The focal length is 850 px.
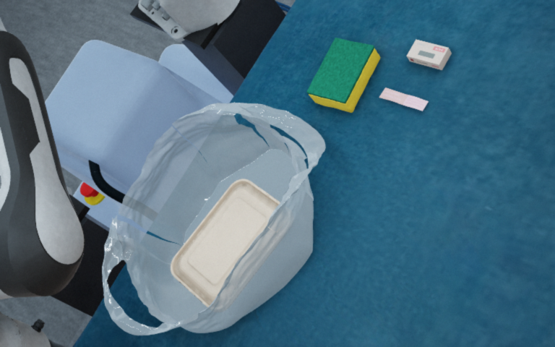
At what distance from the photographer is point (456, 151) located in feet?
3.755

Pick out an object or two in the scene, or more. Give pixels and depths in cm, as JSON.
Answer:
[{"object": "pale pink strip", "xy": [394, 96], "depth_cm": 122.6}, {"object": "clear plastic bag", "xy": [258, 274], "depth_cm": 108.1}, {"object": "small white box", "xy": [440, 57], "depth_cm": 120.5}]

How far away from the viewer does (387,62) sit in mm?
1264

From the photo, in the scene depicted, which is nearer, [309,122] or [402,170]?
[402,170]

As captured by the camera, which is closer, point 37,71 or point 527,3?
point 527,3

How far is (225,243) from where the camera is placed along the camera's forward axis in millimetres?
1190

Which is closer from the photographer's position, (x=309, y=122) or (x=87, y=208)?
(x=309, y=122)

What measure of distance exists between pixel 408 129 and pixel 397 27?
18.1 centimetres

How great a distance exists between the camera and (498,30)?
1199 mm

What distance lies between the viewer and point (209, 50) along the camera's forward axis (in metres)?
1.507

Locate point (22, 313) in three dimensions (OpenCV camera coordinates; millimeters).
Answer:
(-702, 385, 2351)

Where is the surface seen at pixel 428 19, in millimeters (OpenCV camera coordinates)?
(223, -229, 1265)

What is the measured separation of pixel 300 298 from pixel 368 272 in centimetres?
10.2

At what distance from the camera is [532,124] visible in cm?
111.1

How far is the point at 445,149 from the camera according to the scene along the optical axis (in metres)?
1.154

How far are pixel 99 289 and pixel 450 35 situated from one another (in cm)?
73.5

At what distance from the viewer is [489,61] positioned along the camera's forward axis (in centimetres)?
118.4

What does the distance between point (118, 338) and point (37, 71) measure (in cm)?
173.5
